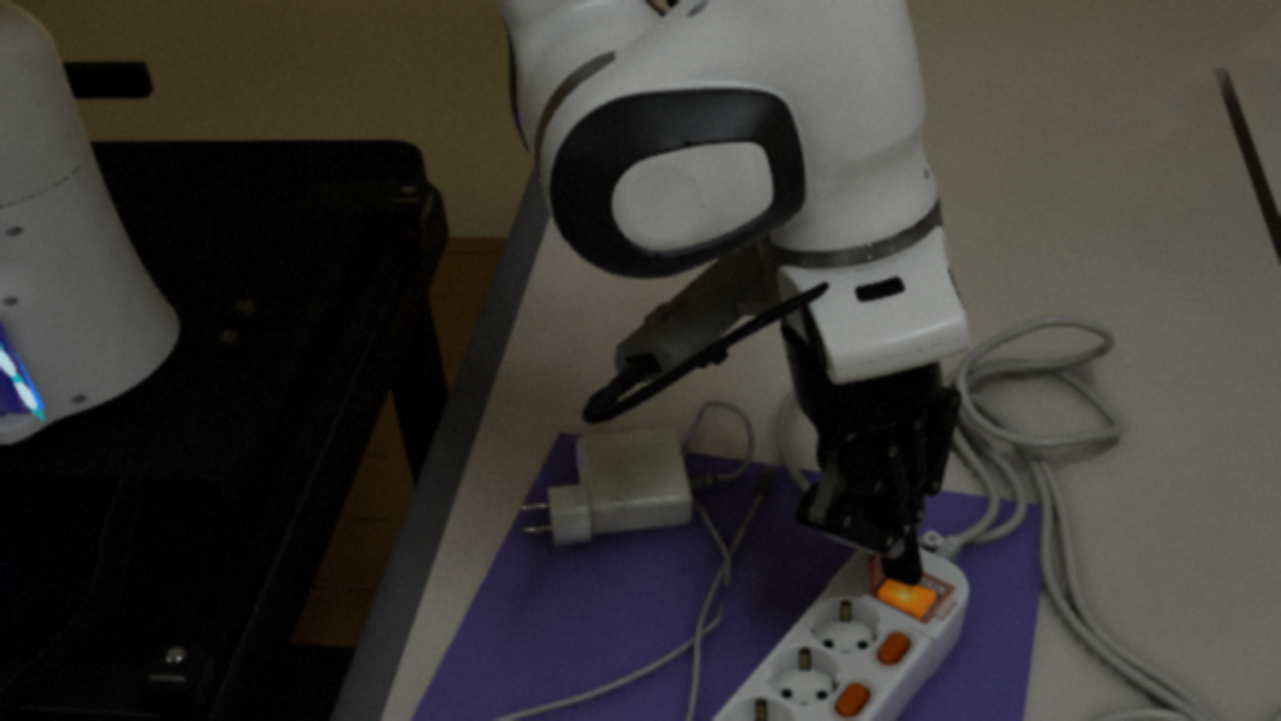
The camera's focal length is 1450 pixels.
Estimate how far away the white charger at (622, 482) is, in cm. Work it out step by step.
Actual size ≈ 9.0 cm
Edge pixels: (548, 496), (686, 471)
Size in pixels = √((686 − 548)² + (496 − 471)²) = 140 px
Distance from the camera = focal length × actual size / size in pixels = 1450 × 9.0 / 140 = 93.2 cm
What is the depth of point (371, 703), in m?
0.833
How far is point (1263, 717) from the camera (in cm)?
77.9
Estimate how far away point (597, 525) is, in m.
0.907
